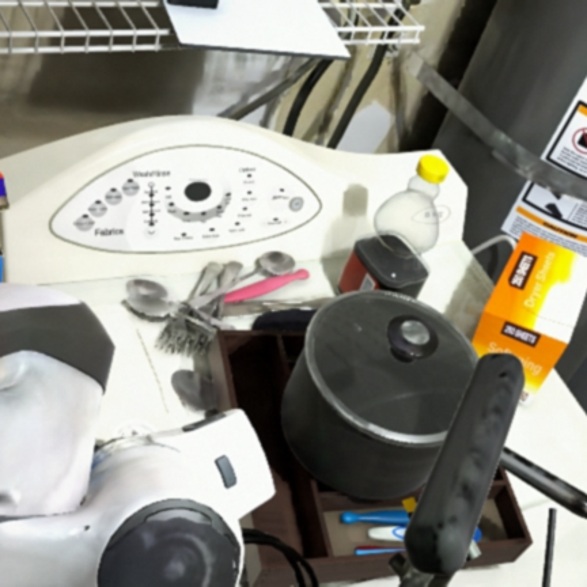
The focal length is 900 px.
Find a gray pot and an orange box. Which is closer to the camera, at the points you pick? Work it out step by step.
Gray pot: pixel (389, 468), depth ≈ 88.9 cm
Orange box: pixel (544, 305), depth ≈ 114.8 cm
Depths: 88.9 < 114.8
Closer: gray pot
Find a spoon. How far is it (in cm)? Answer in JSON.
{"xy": [272, 258], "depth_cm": 122.0}
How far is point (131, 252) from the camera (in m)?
1.118
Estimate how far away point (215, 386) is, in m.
1.024
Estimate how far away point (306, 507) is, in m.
0.943
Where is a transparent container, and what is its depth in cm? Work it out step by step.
Location: (404, 261)
Edges: (373, 219), (434, 245)
Apparent size = √((434 − 373)² + (245 − 219)²) = 66 px
Real size ≈ 8.2 cm
Distance from the camera = focal length × real size / apparent size = 900 × 8.2 / 66 = 111.8 cm
